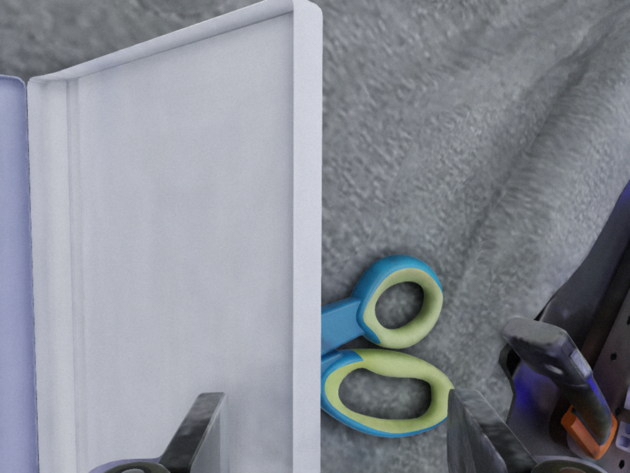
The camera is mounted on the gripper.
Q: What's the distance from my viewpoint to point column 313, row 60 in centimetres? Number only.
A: 10.9
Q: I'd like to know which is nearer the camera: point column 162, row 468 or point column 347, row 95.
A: point column 162, row 468
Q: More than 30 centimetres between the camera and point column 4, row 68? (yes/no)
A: No
